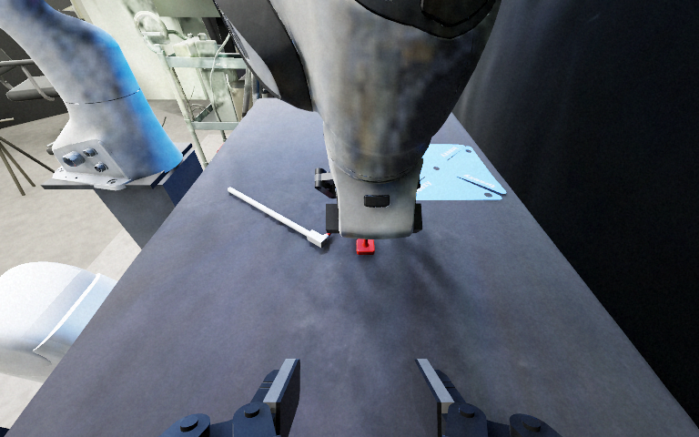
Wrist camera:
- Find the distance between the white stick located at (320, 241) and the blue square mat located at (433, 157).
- around 34.6 cm
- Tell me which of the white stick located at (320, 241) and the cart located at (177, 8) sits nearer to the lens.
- the white stick
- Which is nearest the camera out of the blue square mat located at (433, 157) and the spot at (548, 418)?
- the spot at (548, 418)
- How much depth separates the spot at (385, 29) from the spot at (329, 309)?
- around 22.2 cm
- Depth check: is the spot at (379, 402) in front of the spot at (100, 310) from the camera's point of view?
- yes
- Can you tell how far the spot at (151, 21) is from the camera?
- around 127.6 cm
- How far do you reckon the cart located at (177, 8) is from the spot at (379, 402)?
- around 185.3 cm
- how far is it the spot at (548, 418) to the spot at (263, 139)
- around 67.2 cm
